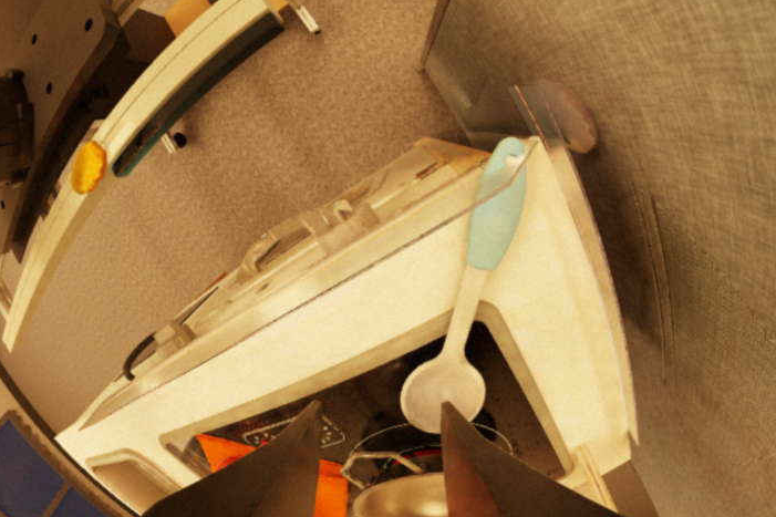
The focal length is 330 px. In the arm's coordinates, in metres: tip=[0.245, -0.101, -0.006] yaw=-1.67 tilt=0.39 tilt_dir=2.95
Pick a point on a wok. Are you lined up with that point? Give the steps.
Wok: pixel (399, 510)
Spot straight below the gripper: (386, 338)
Offset right in the image ≈ 0.009 m
Offset up in the image ≈ -0.144 m
Image right, in the arm's axes = (cos(yaw), sin(yaw)) = (cos(-1.67), sin(-1.67)) = (-0.099, -0.995)
Image up, in the arm's axes = (-sin(yaw), cos(yaw)) = (0.995, -0.099)
Move = offset right × image right + offset up × image up = 0.009 × (-0.099, -0.995) + (-0.144) × (0.995, -0.099) = (-0.144, 0.005) m
New position = tip + move = (0.245, -0.101) + (-0.144, 0.005) = (0.101, -0.096) m
Distance to move = √((-0.144)² + 0.005²) = 0.144 m
Lined up (within 0.02 m)? 0.144 ≥ 0.02, so no
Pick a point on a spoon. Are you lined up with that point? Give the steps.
Spoon: pixel (418, 410)
Spot straight below the gripper: (386, 338)
Offset right in the image ≈ 0.016 m
Offset up in the image ≈ -0.031 m
Image right, in the arm's axes = (cos(yaw), sin(yaw)) = (cos(-1.67), sin(-1.67)) = (-0.099, -0.995)
Image up, in the arm's axes = (-sin(yaw), cos(yaw)) = (0.995, -0.099)
Move = offset right × image right + offset up × image up = 0.016 × (-0.099, -0.995) + (-0.031) × (0.995, -0.099) = (-0.032, -0.013) m
New position = tip + move = (0.245, -0.101) + (-0.032, -0.013) = (0.213, -0.114) m
Distance to move = √((-0.032)² + (-0.013)²) = 0.035 m
Lined up (within 0.02 m)? 0.035 ≥ 0.02, so no
